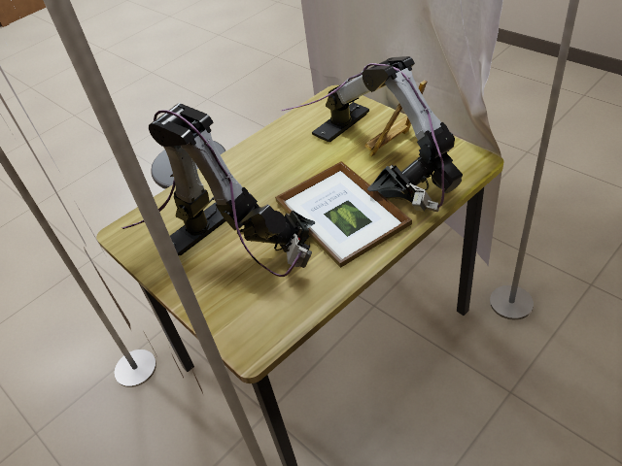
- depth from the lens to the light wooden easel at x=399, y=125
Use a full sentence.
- The distance between the camera and the light wooden easel at x=399, y=125 comes out to 1.81m.
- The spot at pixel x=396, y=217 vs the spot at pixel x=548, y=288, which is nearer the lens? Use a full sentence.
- Of the spot at pixel x=548, y=288 and the spot at pixel x=396, y=217, the one nearer the lens is the spot at pixel x=396, y=217.
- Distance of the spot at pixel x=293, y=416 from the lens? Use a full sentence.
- From the viewpoint of this photo, the spot at pixel x=293, y=416 is 2.01m away.
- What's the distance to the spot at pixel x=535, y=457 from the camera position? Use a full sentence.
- Along the camera's viewing axis, the spot at pixel x=535, y=457 is 1.82m out.
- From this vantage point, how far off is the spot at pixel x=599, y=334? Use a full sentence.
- In this image, the depth of the spot at pixel x=599, y=334 is roughly 2.09m.
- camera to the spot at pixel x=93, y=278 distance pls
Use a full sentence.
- Seen from the camera, the spot at pixel x=93, y=278 lies at a depth of 2.60m.
